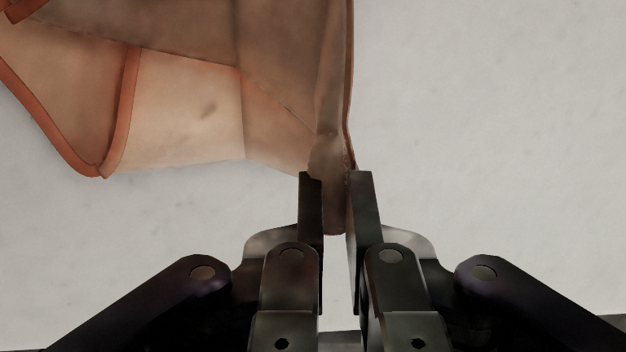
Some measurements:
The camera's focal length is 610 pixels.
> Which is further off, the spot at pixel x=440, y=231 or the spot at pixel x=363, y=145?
the spot at pixel x=440, y=231
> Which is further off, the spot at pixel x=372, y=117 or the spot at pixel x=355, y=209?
the spot at pixel x=372, y=117
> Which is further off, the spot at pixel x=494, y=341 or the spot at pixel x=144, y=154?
the spot at pixel x=144, y=154
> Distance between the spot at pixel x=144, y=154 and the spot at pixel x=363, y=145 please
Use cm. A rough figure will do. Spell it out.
ten centimetres
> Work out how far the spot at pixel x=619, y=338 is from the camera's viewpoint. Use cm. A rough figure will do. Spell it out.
eleven centimetres
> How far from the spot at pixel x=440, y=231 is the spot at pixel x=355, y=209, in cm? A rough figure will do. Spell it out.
eighteen centimetres
